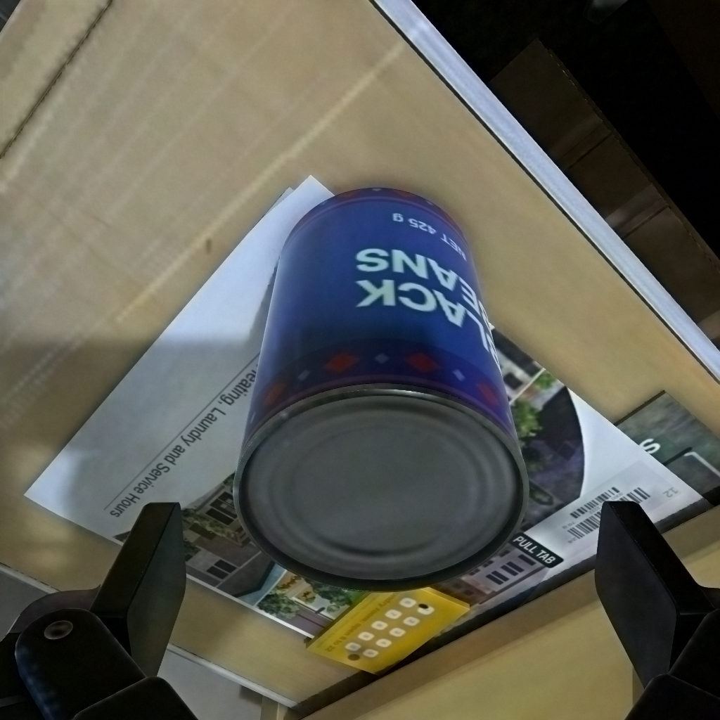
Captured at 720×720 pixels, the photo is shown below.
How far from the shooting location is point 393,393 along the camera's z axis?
6.16 inches

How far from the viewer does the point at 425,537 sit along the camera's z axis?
0.628 feet

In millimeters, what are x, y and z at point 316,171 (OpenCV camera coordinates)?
(-15, -65, 247)

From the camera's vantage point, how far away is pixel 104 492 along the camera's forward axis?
342 mm

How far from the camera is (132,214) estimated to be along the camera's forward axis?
257mm

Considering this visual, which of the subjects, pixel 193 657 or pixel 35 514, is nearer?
pixel 35 514

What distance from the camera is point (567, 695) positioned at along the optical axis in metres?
0.394

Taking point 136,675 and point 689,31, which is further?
point 689,31

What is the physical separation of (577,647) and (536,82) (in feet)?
1.823

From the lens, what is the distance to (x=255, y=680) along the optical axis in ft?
1.496

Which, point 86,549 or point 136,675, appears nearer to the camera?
point 136,675

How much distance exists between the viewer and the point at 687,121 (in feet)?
3.055

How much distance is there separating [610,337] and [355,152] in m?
0.129

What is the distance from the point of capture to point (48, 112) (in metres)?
0.235

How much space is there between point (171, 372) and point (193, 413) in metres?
0.023

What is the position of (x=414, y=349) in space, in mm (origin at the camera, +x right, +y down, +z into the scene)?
(13, -2, 170)

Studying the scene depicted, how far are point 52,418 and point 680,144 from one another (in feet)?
2.967
